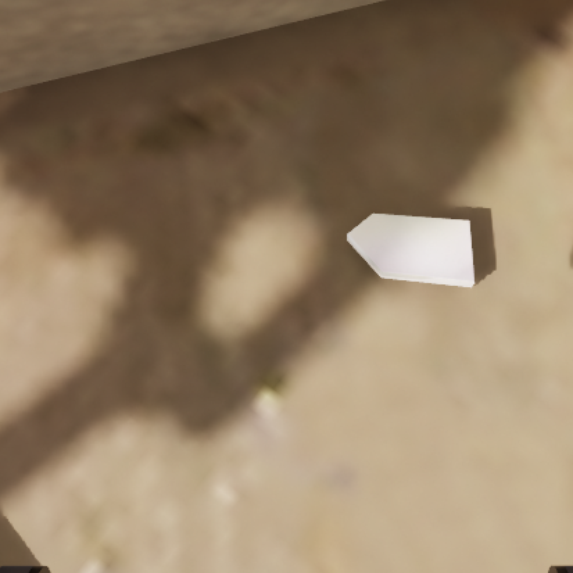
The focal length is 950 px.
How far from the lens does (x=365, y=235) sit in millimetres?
270

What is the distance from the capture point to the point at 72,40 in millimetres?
270

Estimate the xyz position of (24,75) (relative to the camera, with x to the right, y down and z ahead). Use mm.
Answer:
(-76, -61, 282)

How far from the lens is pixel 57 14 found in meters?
0.256

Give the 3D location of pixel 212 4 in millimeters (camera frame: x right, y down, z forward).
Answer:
(-20, -78, 269)

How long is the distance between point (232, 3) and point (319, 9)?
0.029 meters

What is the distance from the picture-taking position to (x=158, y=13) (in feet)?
0.875

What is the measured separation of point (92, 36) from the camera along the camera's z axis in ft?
0.887

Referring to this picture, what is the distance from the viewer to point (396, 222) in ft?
0.887

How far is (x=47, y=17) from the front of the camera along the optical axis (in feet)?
0.840

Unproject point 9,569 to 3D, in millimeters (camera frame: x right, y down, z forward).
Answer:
(-42, 43, 143)

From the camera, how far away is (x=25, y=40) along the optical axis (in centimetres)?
26.5

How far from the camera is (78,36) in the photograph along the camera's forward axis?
10.58 inches
